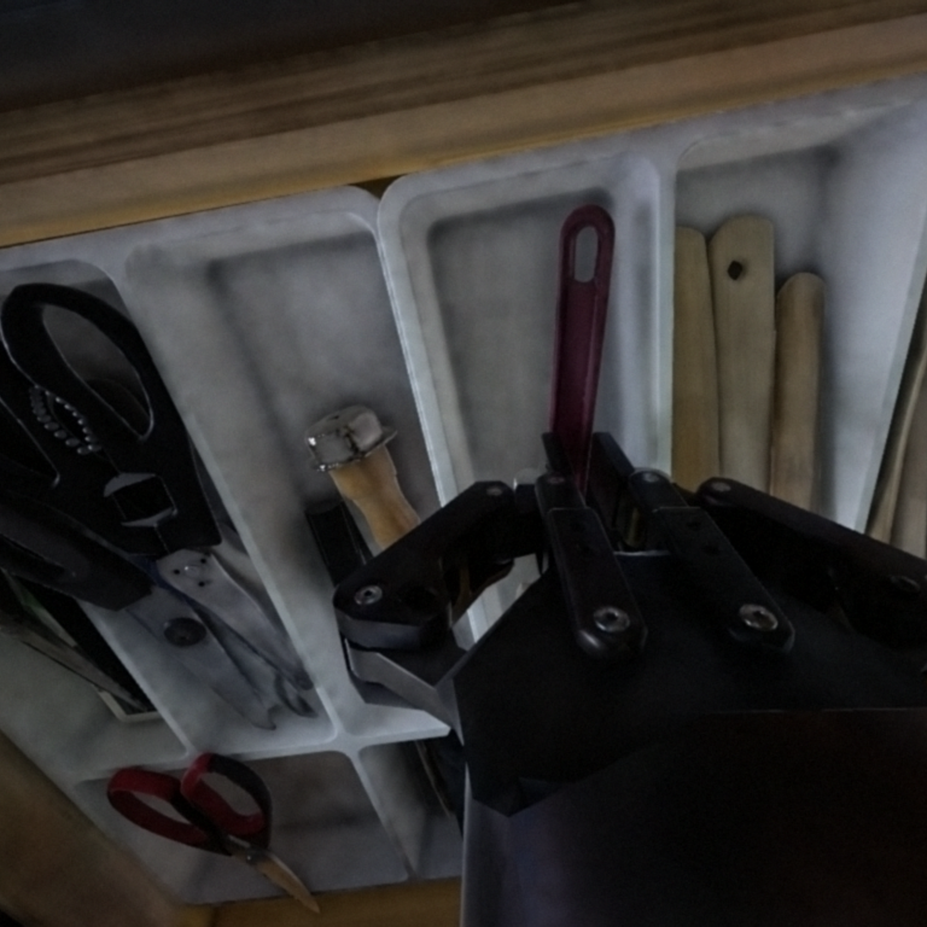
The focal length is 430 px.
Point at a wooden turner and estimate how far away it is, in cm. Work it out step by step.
Pixel: (730, 304)
Edges: (715, 356), (774, 355)
Apparent size = sqrt((774 - 715)**2 + (356 - 355)**2) = 59 px
True size ~ 2.6 cm
Depth = focal length * true size / apparent size = 430 * 2.6 / 59 = 18.9 cm
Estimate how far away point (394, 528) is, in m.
0.216
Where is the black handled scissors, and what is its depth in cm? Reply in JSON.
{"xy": [81, 473], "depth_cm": 17.2}
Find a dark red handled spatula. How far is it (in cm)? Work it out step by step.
Pixel: (579, 397)
Edges: (552, 350), (603, 354)
Apparent size = sqrt((603 - 552)**2 + (354 - 350)**2) = 51 px
True size ~ 1.9 cm
Depth = focal length * true size / apparent size = 430 * 1.9 / 51 = 16.0 cm
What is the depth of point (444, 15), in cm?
9.3
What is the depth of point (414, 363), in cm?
16.4
